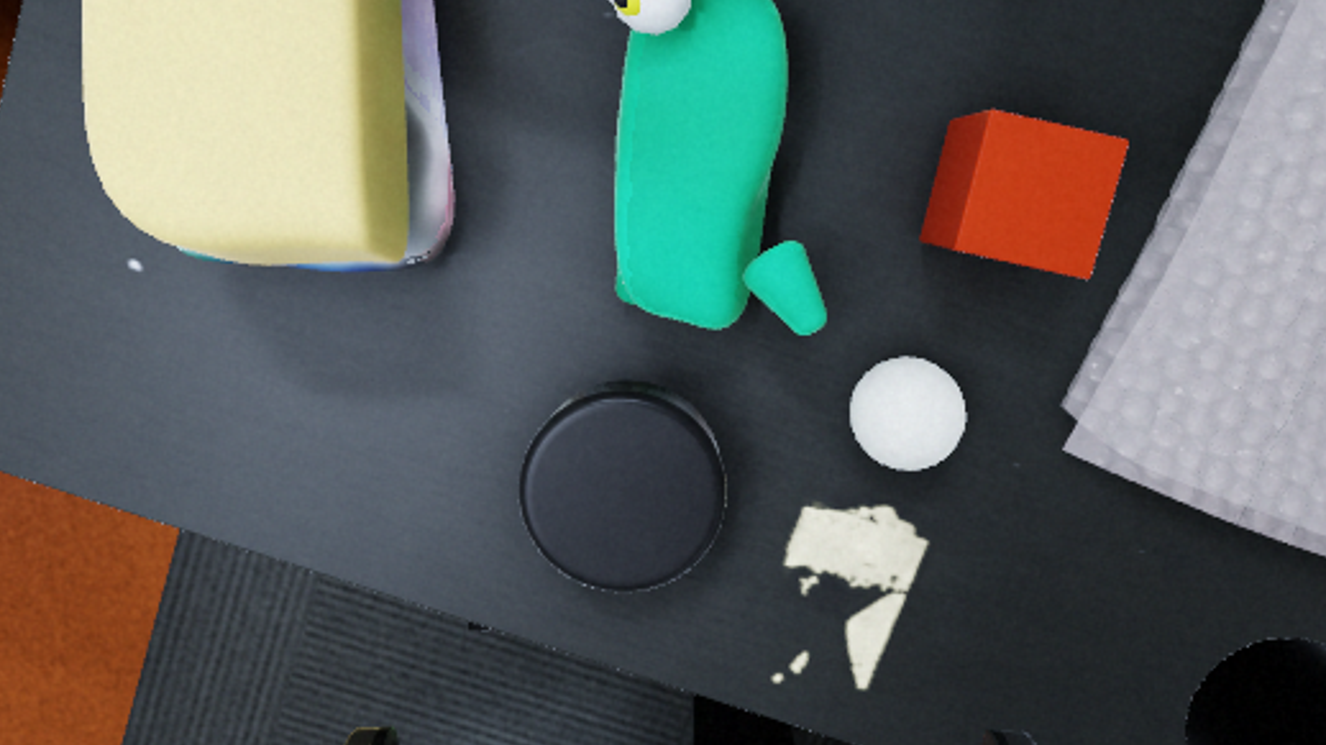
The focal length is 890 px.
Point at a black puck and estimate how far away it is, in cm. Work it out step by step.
Position in the image: (607, 459)
Endpoints: (550, 563), (698, 414)
Size in the image = sqrt((698 - 550)**2 + (563 - 414)**2) = 210 px
True size ~ 7.2 cm
Depth = focal length * true size / size in the image = 890 * 7.2 / 210 = 30.5 cm
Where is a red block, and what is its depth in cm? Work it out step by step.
Position in the image: (979, 200)
Endpoints: (937, 171), (1108, 210)
Size in the image = sqrt((1108 - 937)**2 + (210 - 171)**2) = 175 px
True size ~ 5.7 cm
Depth = focal length * true size / size in the image = 890 * 5.7 / 175 = 29.0 cm
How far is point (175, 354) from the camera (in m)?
0.325
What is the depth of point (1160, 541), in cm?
33.4
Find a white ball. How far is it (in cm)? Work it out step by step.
Position in the image: (925, 426)
Endpoints: (907, 355), (907, 471)
Size in the image = 471 - 355 = 116 px
True size ~ 3.9 cm
Depth = focal length * true size / size in the image = 890 * 3.9 / 116 = 29.9 cm
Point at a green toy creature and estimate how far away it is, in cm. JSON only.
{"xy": [728, 136], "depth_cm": 26.2}
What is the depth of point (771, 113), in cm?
26.3
